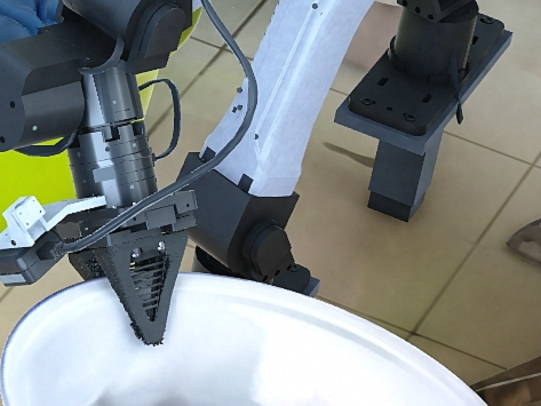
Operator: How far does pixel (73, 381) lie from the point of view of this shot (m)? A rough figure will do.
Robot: 3.1 meters.
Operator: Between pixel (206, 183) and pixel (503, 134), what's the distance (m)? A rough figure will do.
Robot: 0.7 meters.
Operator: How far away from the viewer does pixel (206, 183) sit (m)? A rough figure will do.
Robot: 3.3 meters.
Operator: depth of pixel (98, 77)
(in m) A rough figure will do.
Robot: 3.1 meters.
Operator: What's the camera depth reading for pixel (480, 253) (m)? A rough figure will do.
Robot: 3.8 meters.
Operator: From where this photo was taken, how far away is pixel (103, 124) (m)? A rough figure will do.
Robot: 3.1 meters.
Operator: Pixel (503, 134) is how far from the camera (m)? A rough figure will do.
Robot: 4.0 meters.
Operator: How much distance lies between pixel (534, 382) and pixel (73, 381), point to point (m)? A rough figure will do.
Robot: 0.6 meters.
